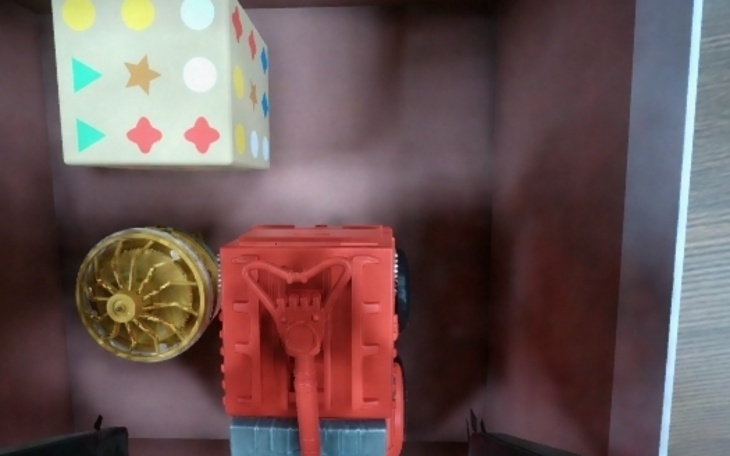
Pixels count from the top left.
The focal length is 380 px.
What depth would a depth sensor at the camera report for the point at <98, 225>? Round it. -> 6 inches
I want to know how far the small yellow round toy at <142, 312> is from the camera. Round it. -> 5 inches
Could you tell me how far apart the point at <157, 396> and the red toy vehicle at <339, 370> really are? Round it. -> 5 inches
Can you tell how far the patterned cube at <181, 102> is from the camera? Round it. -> 4 inches
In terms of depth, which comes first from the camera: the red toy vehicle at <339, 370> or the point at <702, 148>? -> the red toy vehicle at <339, 370>
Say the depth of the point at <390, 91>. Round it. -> 6 inches
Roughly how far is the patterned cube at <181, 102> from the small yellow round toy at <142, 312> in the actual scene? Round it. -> 3 inches
